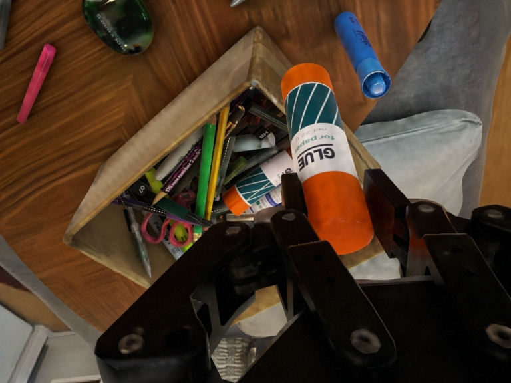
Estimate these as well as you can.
vertical aim offset for the pink scissors seen at (143, 229), gripper frame ... 13.4 cm down
claw tip to the patterned pencil seen at (188, 163) distance ... 20.1 cm
the green pencil seen at (211, 129) horizontal side vs hand ... left
camera-to-pink highlighter seen at (26, 105) distance ... 36.4 cm
left/right shift for the pink highlighter seen at (26, 105) ... 24.7 cm left
